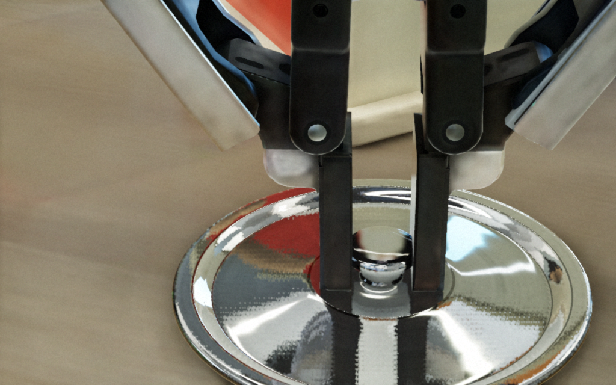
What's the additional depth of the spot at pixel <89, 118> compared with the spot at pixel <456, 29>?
13.3 cm.
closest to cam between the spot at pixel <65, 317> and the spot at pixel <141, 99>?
The spot at pixel <65, 317>.
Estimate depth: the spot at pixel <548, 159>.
36.6 cm.
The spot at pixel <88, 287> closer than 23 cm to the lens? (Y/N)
N.
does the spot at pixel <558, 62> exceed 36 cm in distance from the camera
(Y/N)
N.
